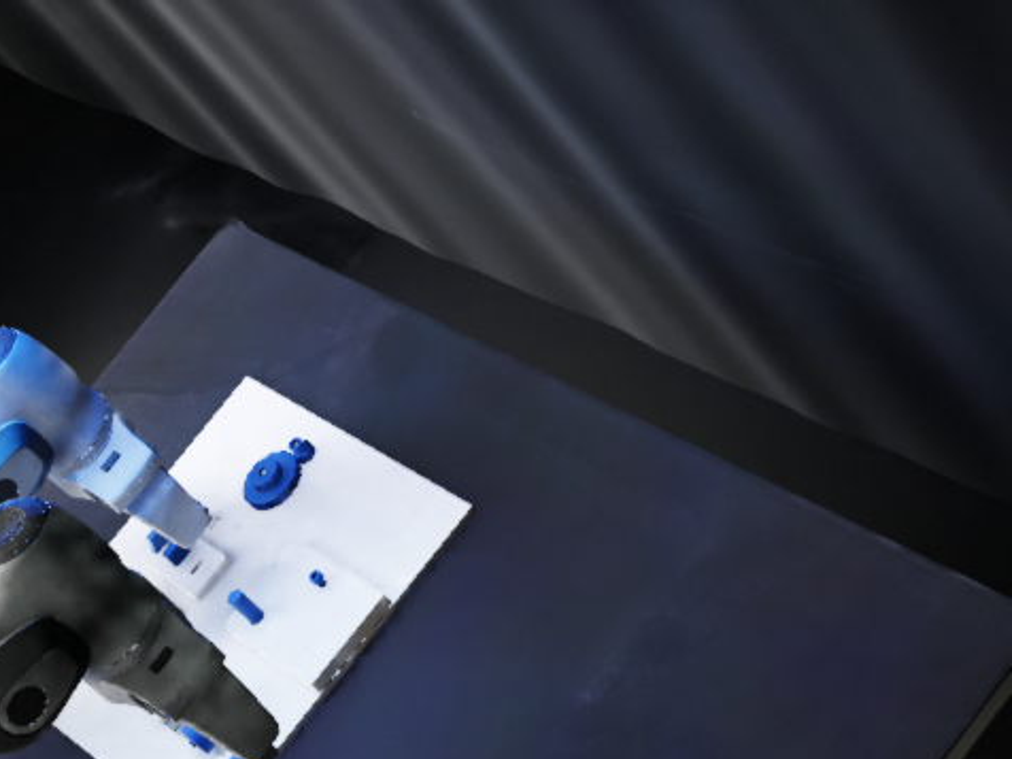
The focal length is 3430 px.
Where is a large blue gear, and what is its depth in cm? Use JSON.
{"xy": [277, 490], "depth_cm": 322.5}
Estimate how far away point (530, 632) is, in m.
2.94
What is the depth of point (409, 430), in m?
3.19
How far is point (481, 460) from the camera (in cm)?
310.8
